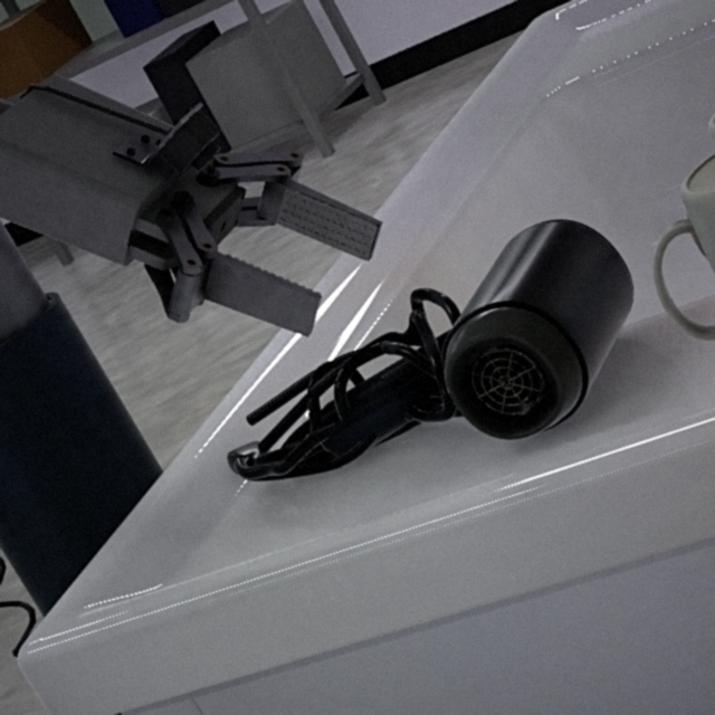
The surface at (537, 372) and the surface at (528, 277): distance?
52 mm
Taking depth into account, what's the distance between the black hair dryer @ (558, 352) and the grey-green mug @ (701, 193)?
112 mm
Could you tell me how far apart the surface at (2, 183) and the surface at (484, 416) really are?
278 mm
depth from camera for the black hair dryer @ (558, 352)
1060 mm
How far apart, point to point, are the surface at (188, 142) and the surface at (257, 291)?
87 mm
